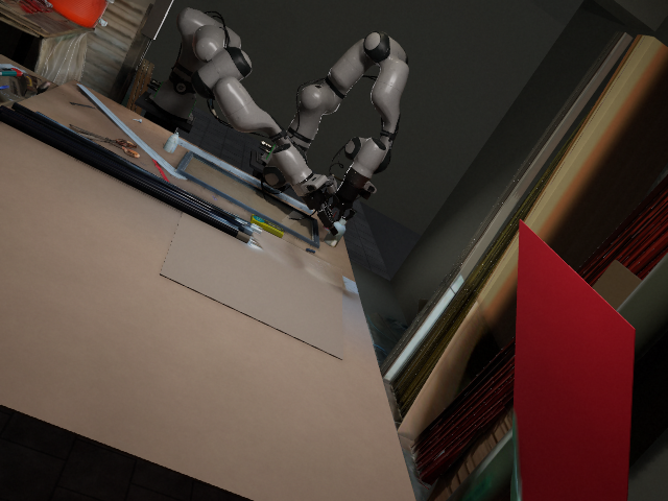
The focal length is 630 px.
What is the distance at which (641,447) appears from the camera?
2.210 m

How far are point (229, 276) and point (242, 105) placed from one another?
756 mm

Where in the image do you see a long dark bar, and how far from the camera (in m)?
(71, 151), 1.675 m

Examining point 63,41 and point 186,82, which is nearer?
point 186,82

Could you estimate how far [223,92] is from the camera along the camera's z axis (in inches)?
82.35

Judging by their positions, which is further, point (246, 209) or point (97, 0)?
point (97, 0)

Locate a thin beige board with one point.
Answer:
[241,268]

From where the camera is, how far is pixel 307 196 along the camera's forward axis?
2.179 metres

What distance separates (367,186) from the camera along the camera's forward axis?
234.6 cm

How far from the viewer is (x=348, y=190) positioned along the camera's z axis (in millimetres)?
2332

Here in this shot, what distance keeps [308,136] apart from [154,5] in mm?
1239

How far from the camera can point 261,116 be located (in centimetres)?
216.2

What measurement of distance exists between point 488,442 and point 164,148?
5.373 ft

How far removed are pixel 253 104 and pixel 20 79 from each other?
0.759 meters

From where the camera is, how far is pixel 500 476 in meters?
2.099

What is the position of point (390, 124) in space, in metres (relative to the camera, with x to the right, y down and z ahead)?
(0.216, -0.478, 2.399)

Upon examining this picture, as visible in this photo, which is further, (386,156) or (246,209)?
(386,156)

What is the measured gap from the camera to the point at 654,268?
187.5 cm

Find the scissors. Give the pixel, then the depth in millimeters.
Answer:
[99,138], 1896 millimeters

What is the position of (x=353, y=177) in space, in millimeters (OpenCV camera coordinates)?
(71, -266, 2313)
